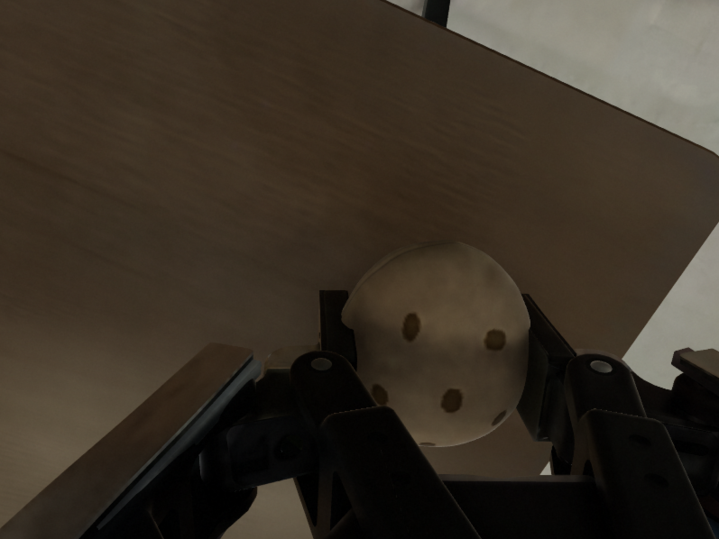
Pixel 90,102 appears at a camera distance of 0.165 m.
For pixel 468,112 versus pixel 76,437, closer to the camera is pixel 468,112.
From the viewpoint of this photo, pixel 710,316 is 1.053 m away.
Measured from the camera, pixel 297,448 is 0.118 m away.
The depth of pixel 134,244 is 0.183 m.
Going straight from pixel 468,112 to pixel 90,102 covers 0.104 m.
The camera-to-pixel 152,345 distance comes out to 0.199 m.
